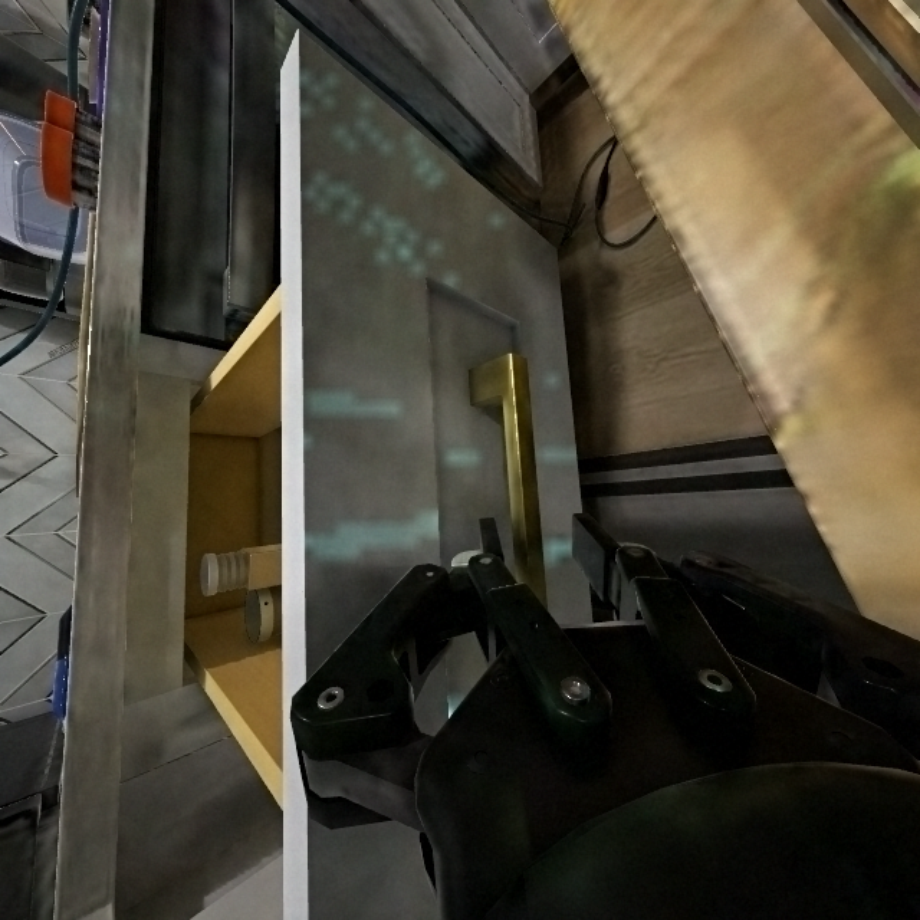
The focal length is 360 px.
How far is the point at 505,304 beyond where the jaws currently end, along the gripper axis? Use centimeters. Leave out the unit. 6.4
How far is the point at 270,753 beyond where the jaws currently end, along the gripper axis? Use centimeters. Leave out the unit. 0.6
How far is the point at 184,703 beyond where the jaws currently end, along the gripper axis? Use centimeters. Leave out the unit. 12.4
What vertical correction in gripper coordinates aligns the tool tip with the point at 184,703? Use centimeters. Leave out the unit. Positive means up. -22.7
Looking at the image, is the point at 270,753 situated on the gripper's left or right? left
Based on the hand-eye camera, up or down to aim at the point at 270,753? down
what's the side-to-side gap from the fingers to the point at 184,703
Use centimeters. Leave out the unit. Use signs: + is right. -29.0
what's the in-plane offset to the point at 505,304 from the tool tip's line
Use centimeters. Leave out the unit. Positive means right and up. -0.8, +11.1
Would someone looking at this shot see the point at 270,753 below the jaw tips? yes
